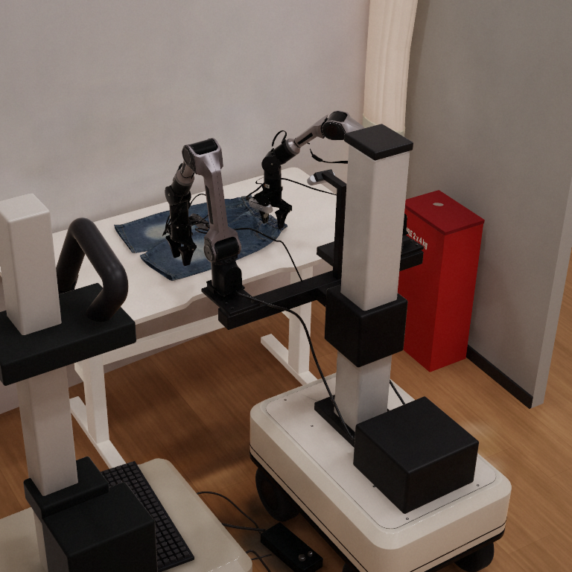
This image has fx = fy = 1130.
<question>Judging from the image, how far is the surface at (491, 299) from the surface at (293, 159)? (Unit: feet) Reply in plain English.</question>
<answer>The surface at (293, 159) lies at a distance from the surface at (491, 299) of about 3.0 ft.</answer>
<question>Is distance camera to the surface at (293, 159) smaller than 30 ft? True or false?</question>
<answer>true</answer>
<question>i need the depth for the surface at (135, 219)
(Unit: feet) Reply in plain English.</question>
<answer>The estimated depth of the surface at (135, 219) from the camera is 12.8 ft.</answer>
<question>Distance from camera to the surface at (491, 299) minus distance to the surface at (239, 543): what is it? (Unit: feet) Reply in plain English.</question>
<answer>Relative to the surface at (239, 543), the surface at (491, 299) is further back by 2.1 ft.</answer>
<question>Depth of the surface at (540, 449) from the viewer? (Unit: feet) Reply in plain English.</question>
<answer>From the viewpoint of this photo, the surface at (540, 449) is 13.3 ft away.</answer>
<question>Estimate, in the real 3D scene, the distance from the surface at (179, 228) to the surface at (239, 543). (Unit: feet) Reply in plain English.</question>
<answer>The Euclidean distance from the surface at (179, 228) to the surface at (239, 543) measures 3.4 ft.</answer>
